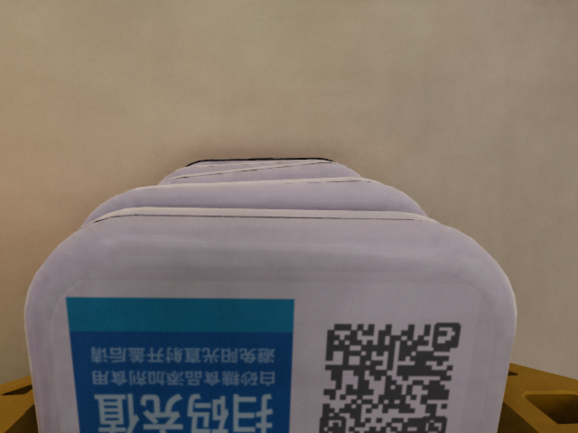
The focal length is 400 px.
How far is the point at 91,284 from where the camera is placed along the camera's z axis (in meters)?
0.043

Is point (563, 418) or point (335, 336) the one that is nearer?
point (335, 336)

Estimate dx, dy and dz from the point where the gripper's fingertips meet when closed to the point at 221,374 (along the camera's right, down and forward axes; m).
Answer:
(-0.002, -0.017, -0.045)

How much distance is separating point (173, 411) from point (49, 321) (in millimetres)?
18

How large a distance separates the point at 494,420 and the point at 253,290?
1.37 inches

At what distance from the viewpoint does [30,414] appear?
6.7cm

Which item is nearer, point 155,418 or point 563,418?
point 155,418

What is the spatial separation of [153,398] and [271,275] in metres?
0.021

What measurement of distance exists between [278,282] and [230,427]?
0.064 ft

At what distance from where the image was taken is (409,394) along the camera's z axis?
4.9cm

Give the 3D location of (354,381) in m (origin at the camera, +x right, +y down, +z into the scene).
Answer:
(0.008, 0.019, 0.048)

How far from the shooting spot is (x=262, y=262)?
0.044m

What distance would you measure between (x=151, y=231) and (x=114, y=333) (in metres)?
0.012

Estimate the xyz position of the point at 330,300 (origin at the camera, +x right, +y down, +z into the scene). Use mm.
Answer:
(5, 9, 45)

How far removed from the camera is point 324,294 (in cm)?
4.5

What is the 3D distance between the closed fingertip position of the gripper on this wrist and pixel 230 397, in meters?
0.046

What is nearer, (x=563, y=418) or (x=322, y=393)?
(x=322, y=393)

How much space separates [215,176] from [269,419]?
58mm

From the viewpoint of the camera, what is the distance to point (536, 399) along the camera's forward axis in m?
0.072

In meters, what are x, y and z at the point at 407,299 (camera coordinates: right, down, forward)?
(0.013, 0.009, 0.046)

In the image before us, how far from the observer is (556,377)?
0.077m

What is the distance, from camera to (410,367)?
0.158 ft

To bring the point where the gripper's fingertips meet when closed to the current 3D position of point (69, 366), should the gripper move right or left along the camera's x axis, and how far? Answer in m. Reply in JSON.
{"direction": "left", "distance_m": 0.019}

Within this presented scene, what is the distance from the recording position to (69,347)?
44mm
